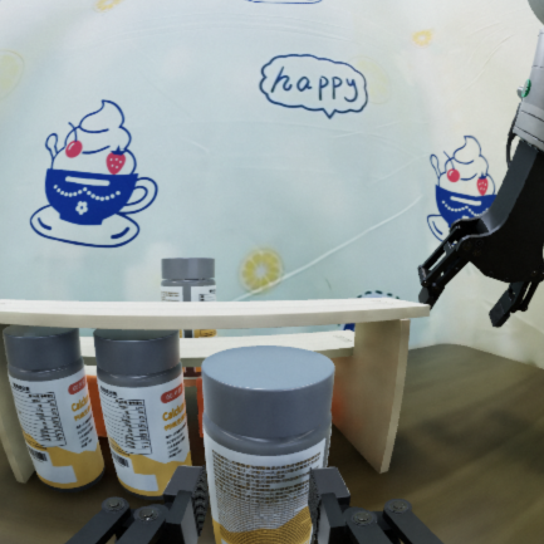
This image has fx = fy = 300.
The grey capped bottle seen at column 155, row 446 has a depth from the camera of 13.7 cm.
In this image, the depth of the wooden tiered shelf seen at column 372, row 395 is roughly 18.9 cm.
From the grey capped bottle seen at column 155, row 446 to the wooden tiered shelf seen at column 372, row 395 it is 14.6 cm.
